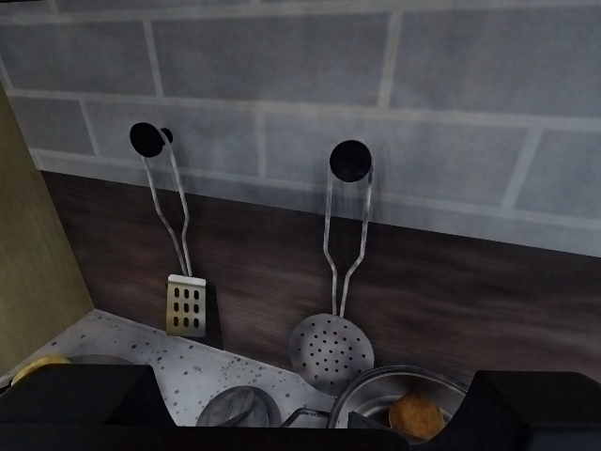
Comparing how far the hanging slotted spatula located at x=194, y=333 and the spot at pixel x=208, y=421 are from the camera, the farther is the hanging slotted spatula located at x=194, y=333.
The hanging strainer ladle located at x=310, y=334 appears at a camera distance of 0.179 m.
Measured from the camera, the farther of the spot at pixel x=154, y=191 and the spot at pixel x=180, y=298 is the spot at pixel x=180, y=298.
